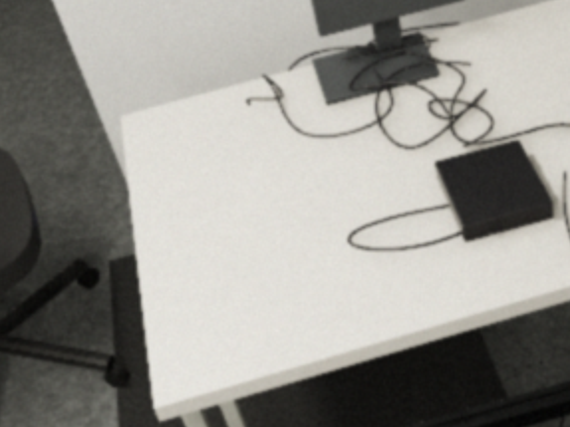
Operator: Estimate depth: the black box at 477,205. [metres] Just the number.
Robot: 1.61
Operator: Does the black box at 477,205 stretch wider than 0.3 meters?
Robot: No
